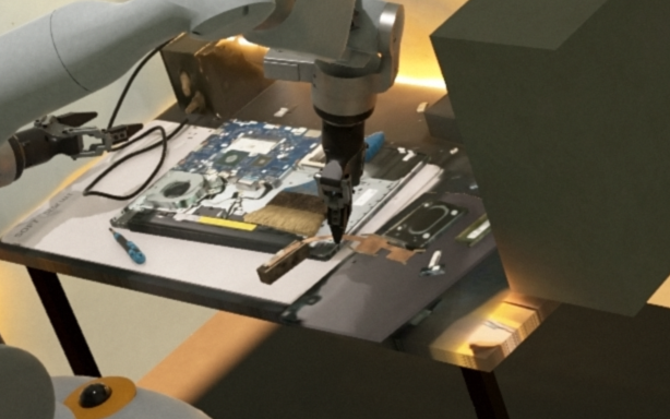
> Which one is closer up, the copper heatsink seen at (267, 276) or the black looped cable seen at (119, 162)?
copper heatsink
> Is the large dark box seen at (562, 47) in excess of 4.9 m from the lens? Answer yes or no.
no
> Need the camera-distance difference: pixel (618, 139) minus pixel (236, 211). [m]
-0.50
